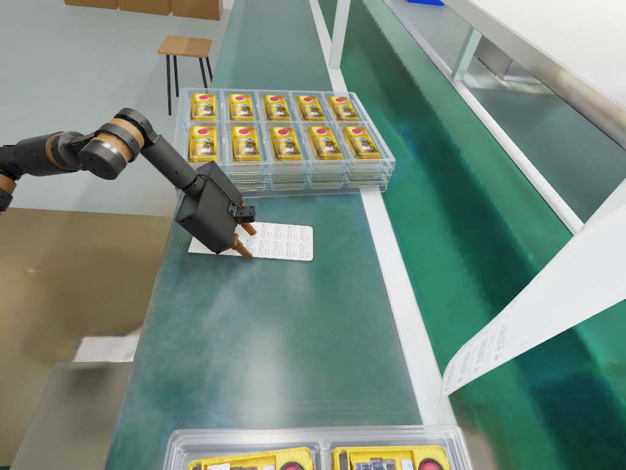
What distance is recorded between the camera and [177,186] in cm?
56.2

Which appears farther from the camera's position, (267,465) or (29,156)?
(29,156)

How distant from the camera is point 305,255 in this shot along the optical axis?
2.287 ft

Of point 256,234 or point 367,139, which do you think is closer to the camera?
point 256,234

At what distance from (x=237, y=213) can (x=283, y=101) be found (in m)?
0.481

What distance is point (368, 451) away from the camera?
0.419 m

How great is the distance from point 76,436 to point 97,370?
0.381 ft

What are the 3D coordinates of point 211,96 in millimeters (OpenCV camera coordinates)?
(-270, -368, 936)

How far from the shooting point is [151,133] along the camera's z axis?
512 millimetres

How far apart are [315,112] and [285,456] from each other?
2.659 ft

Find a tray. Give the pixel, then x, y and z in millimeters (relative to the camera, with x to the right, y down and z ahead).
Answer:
(274, 185), at (-86, -111, 794)

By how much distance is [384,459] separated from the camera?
420 mm

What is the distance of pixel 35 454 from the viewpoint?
1.939ft

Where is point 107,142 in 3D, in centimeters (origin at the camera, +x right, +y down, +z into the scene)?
(-26.6, -11.9, 45.3)

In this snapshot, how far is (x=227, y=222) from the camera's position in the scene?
1.970ft

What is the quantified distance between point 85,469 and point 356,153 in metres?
0.794

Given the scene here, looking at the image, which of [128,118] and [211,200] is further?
[211,200]

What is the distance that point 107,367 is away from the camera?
0.701 meters
